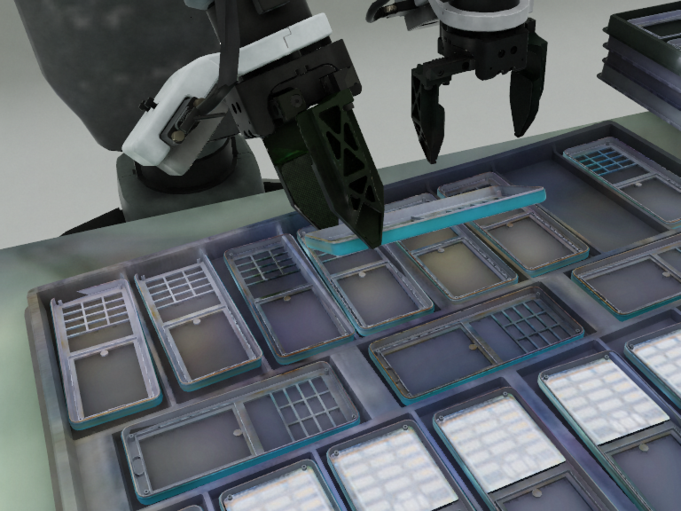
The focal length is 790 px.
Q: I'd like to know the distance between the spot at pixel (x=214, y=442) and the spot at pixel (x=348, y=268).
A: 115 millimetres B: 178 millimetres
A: B
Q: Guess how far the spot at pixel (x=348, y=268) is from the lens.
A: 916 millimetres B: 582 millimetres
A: B
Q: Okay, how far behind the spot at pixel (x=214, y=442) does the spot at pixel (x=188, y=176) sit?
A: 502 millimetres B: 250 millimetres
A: B
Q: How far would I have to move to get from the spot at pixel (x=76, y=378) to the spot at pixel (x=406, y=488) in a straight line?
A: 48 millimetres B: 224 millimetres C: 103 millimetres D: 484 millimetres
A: B
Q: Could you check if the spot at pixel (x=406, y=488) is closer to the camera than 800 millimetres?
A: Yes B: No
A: A
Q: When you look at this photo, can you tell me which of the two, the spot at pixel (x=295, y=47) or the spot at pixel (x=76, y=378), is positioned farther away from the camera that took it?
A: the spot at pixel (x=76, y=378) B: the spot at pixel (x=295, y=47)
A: A
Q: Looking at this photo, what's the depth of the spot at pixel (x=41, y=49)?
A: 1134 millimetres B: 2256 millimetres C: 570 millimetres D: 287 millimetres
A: C
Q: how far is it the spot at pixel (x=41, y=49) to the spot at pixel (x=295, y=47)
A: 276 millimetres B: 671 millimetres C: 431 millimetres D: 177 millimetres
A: A
